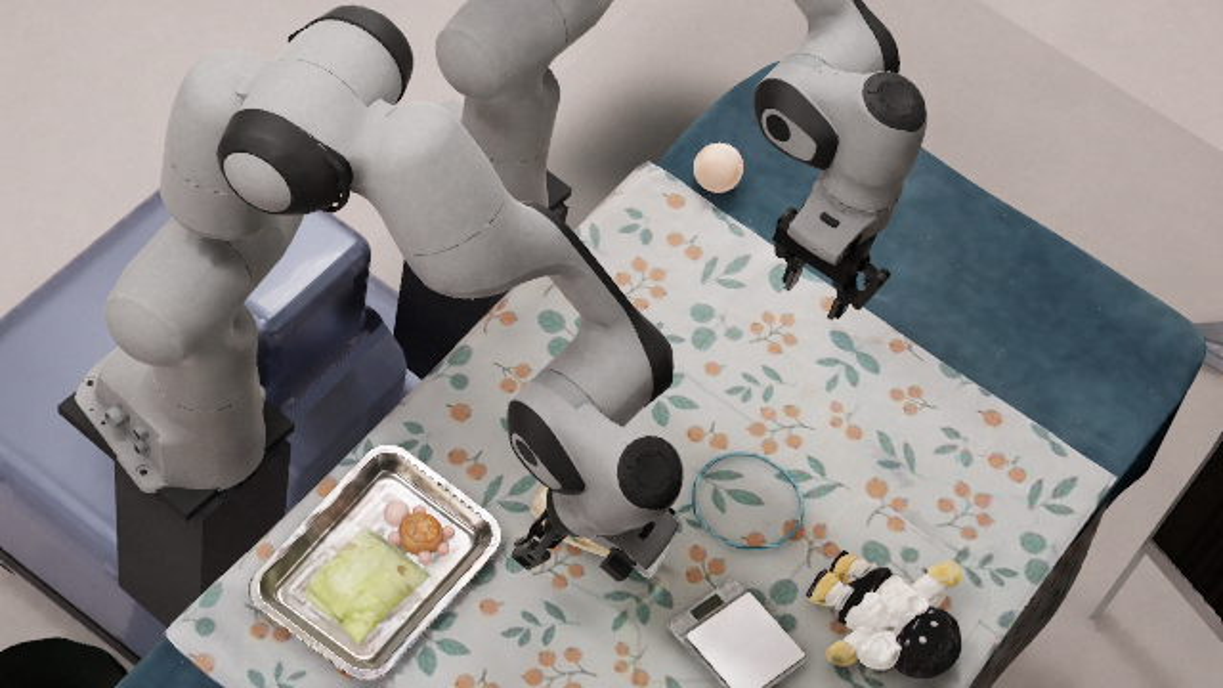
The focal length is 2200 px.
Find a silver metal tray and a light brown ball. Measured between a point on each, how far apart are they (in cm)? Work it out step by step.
Silver metal tray: at (287, 591), depth ≈ 239.6 cm
Light brown ball: at (721, 163), depth ≈ 278.0 cm
Offset in the image plane ≈ 70.0 cm
Depth offset = 278.0 - 239.6 = 38.4 cm
Total distance = √(offset in the image plane² + depth offset²) = √(70.0² + 38.4²) = 79.8 cm
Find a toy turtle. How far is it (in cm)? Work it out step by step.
Location: (423, 537)
Edge pixels: (384, 510), (448, 553)
Size in the image = √((448 - 384)² + (553 - 510)²) = 77 px
Actual size ≈ 8.6 cm
Depth = focal length · actual size / size in the image = 2200 · 8.6 / 77 = 245.7 cm
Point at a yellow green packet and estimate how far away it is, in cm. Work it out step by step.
Location: (356, 587)
Edge pixels: (331, 617), (399, 549)
Size in the image = √((399 - 331)² + (617 - 549)²) = 96 px
Actual size ≈ 11.0 cm
Depth = focal length · actual size / size in the image = 2200 · 11.0 / 96 = 252.1 cm
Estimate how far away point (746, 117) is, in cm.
291.1
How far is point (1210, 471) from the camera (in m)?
3.06
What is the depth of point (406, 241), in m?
1.94
